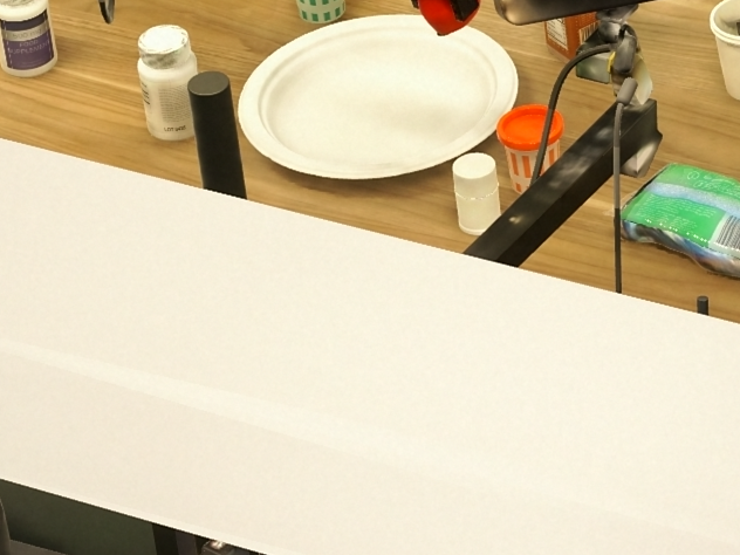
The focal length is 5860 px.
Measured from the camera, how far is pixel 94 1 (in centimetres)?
476.4

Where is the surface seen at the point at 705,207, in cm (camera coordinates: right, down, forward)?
(25.1, -5.2, 438.9)

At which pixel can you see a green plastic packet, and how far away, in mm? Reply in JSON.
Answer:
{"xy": [735, 231], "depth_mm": 4366}

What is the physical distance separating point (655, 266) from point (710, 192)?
0.228ft

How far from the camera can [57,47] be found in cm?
471.6

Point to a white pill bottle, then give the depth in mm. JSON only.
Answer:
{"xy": [21, 43], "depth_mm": 4664}

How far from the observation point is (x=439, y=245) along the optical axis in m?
4.44

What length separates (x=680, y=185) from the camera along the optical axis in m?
4.42

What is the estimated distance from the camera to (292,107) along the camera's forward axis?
4610 millimetres

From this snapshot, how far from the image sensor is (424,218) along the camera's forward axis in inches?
176.12

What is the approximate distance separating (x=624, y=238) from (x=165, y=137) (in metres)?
0.40

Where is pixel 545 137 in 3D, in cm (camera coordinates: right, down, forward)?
(12.1, -9.7, 405.8)

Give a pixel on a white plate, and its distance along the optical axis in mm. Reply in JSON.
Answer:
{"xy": [354, 69], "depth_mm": 4643}

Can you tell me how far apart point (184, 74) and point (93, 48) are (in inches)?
6.79

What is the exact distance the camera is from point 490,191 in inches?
174.33

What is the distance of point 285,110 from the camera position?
15.112ft

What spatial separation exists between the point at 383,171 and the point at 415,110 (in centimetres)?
11.1
